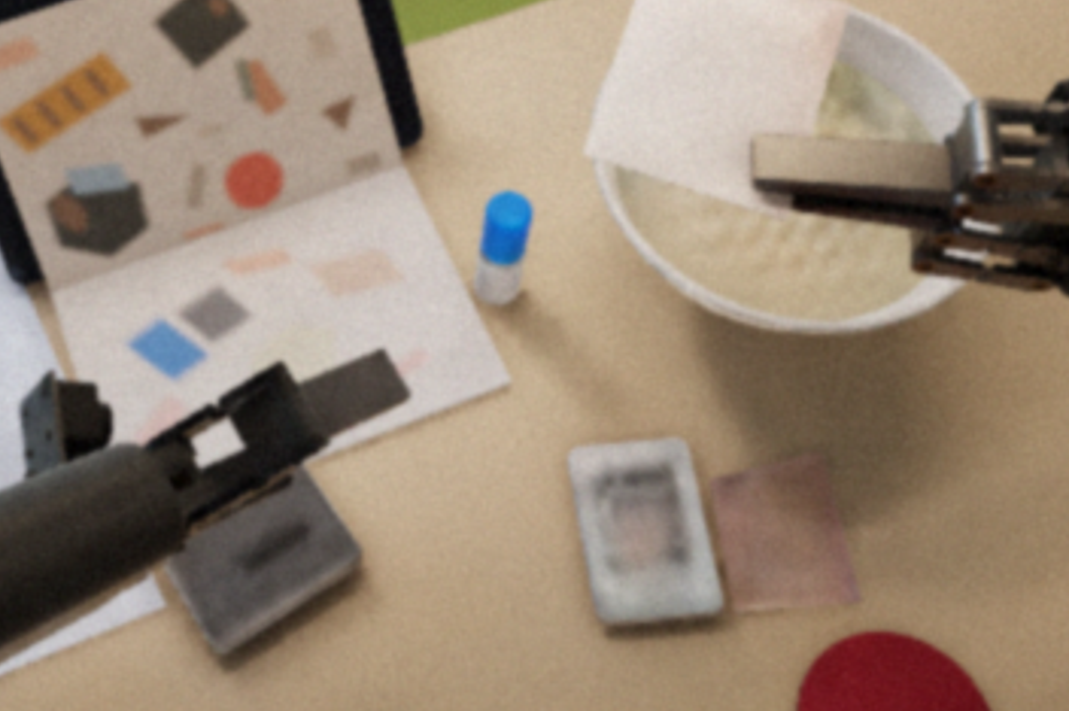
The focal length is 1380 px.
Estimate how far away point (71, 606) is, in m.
0.408
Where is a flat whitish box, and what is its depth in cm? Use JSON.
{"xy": [642, 530], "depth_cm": 69.4}
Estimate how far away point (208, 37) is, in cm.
75.3
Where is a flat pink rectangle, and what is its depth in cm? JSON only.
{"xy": [775, 542], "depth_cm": 69.7}
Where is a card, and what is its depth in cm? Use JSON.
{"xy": [703, 95], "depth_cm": 52.4}
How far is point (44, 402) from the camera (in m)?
0.468
